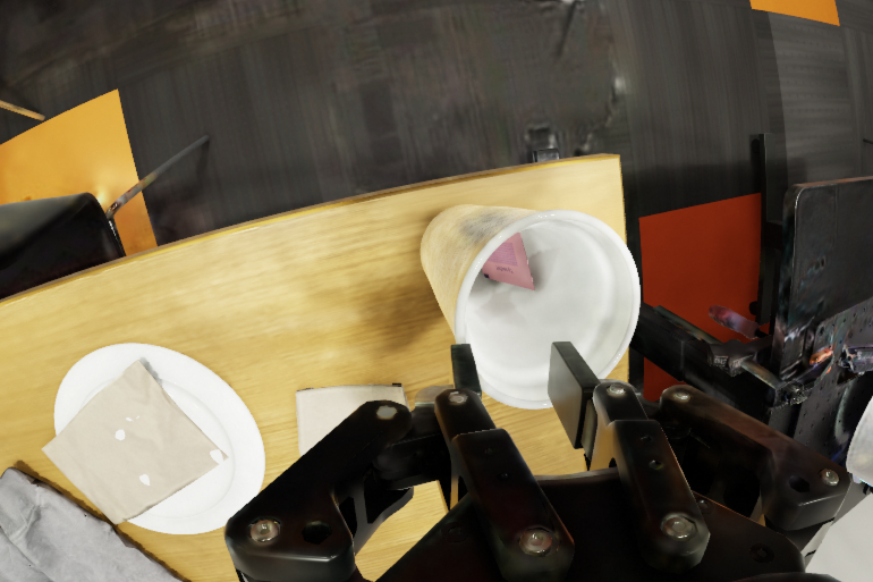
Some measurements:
Query: Is the white plate at [236, 474] higher or lower than the gripper's aim point in the wrist camera, and by what distance (centimeters)? Return JSON. Positive means up.
Result: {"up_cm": -17.0}
Query: Calculate the gripper-frame translation, excluding approach, that aligns the gripper with the brown napkin at [112, 471]. (in centimeters) Return JSON. Use signs: + is right and up.
Result: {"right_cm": -28.5, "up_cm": -16.2}
Query: To point my fingers straight at the surface at [222, 490], up or down in my image? Return JSON.
Result: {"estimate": "down"}
Query: From the camera, how far is the white plate at [236, 474] (centimeters)? Return JSON.
Result: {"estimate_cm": 36.0}
